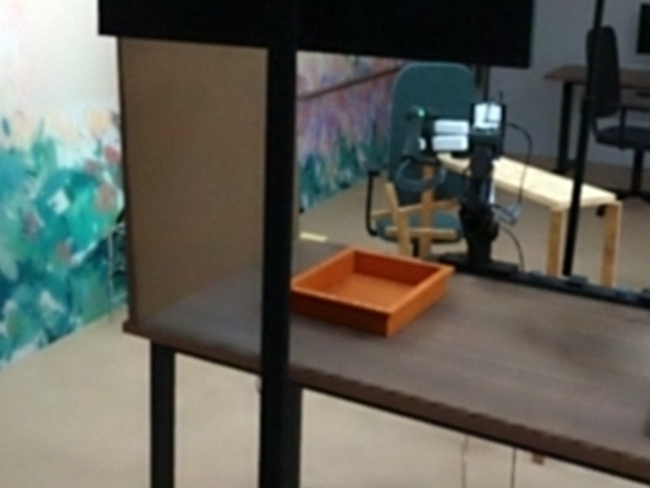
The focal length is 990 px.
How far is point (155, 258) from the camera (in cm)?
229.2
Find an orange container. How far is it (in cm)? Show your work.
Location: (377, 302)
Opposite edges: (295, 277), (430, 304)
Span in the image = sqrt((430 - 295)**2 + (304 - 277)**2) = 138 px
True span ~ 32.8 cm
Distance from the camera = focal length * true span / span in the image = 990 * 32.8 / 138 = 235.3 cm
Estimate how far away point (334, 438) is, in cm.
326.7
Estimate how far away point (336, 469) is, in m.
3.079
